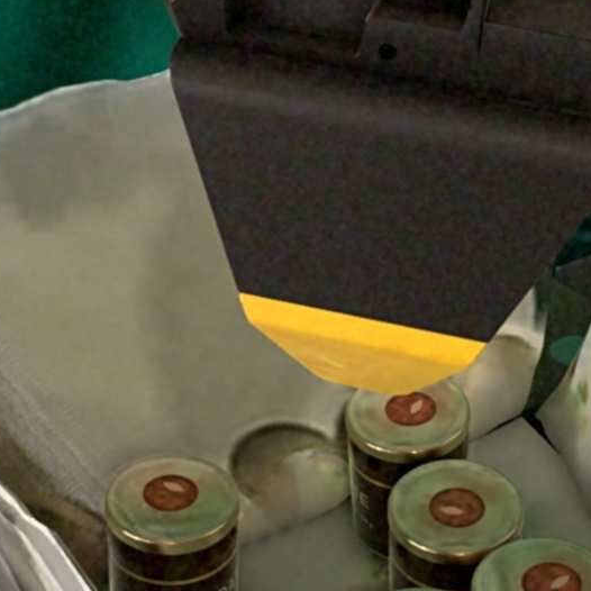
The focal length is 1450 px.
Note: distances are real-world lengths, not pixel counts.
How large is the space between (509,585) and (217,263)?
0.172 metres

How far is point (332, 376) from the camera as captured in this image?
0.236m

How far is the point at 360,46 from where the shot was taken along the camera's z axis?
0.195m

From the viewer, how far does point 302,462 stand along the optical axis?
60.3cm

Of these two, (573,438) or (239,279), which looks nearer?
(239,279)

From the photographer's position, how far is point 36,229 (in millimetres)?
520

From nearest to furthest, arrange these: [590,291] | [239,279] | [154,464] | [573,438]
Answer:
[239,279]
[154,464]
[573,438]
[590,291]

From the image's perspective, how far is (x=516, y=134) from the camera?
0.187 meters

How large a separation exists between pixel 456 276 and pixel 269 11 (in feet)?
0.145

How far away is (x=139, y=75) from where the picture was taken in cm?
65.6

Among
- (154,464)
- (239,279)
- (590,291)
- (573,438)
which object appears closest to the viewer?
(239,279)

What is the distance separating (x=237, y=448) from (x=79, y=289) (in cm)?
10.0

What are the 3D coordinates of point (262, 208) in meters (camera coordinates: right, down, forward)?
(-0.005, -0.012, 0.199)

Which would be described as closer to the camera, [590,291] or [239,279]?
[239,279]

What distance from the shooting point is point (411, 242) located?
7.75 inches

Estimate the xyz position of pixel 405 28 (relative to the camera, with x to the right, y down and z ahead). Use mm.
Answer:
(14, -34, 186)

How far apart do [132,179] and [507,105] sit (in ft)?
1.189

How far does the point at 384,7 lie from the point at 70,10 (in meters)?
0.462

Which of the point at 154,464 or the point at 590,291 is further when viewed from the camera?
the point at 590,291

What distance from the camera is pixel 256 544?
59.8 centimetres

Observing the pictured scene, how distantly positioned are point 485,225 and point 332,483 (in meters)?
0.427

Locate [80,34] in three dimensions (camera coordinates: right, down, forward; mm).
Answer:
(-94, -114, 637)

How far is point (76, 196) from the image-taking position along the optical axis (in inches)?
20.78
